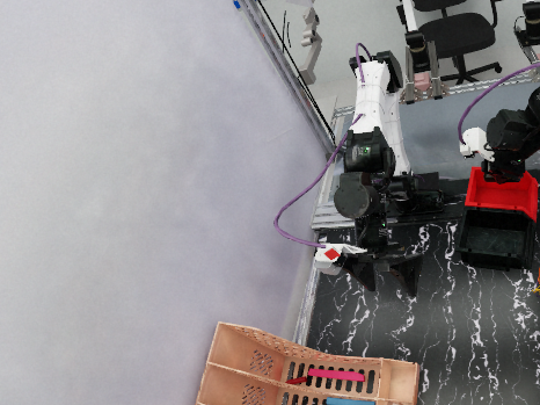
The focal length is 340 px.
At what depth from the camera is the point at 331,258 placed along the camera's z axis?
511 millimetres

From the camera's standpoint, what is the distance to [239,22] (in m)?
0.789

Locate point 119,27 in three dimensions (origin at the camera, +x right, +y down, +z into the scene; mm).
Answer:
(-234, -244, 429)

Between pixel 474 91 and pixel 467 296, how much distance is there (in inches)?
29.74

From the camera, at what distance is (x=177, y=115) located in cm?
55.8

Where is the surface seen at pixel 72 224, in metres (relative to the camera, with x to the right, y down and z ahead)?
(-0.253, 0.034, 0.389)

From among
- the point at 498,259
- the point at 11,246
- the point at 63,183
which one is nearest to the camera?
the point at 11,246

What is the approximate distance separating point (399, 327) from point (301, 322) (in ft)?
0.847

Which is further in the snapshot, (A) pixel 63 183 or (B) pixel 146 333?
(B) pixel 146 333

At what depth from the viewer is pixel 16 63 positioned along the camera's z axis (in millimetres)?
309

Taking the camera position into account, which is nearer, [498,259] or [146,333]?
[146,333]

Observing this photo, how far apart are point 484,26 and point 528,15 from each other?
0.879 m

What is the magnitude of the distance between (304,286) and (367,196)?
0.535m

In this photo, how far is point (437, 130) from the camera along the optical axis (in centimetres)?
97.5

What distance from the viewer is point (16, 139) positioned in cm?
32.0

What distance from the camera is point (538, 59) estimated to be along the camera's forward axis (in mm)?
874

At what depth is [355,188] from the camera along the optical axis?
50.2cm
